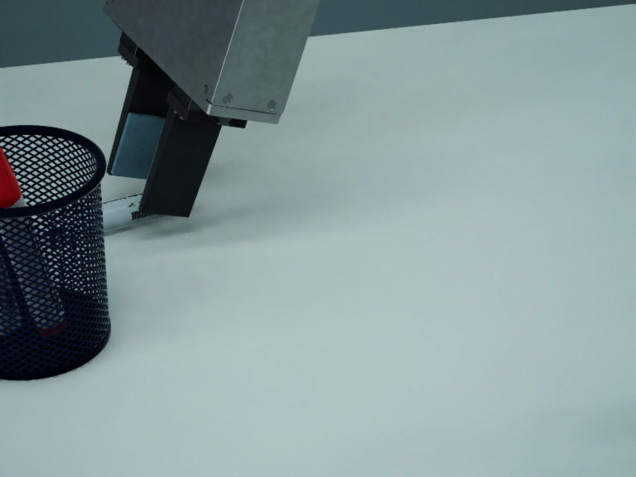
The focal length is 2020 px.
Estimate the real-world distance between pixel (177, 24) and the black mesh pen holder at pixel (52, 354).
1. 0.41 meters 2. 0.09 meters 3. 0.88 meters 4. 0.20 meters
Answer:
4.
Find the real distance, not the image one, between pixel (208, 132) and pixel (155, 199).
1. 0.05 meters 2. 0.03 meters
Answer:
1.
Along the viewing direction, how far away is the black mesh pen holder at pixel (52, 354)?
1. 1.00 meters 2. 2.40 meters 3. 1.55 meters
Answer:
1.
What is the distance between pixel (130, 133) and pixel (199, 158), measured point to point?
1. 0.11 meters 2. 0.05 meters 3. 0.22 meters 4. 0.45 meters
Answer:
2.
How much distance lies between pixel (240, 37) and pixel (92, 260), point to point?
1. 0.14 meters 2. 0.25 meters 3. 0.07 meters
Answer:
1.
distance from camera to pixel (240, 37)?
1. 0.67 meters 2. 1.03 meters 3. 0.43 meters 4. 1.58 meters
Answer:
2.
